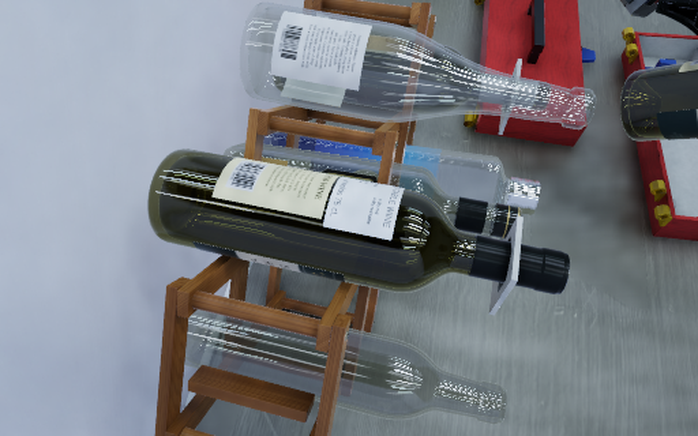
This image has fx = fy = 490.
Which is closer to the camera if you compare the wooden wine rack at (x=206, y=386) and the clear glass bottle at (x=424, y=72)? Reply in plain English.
Of the wooden wine rack at (x=206, y=386) and the clear glass bottle at (x=424, y=72), the lower depth value goes to the wooden wine rack.

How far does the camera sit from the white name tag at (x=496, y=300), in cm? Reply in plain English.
The distance between the lens and the white name tag at (x=496, y=300) is 34.0 centimetres.

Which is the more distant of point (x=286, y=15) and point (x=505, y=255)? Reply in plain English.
Ranking point (x=286, y=15) and point (x=505, y=255) by depth, the farther comes out as point (x=286, y=15).

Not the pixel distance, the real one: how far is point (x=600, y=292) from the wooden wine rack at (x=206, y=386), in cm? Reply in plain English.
distance from point (x=600, y=292) to the wooden wine rack at (x=206, y=386) is roughly 44.1 centimetres

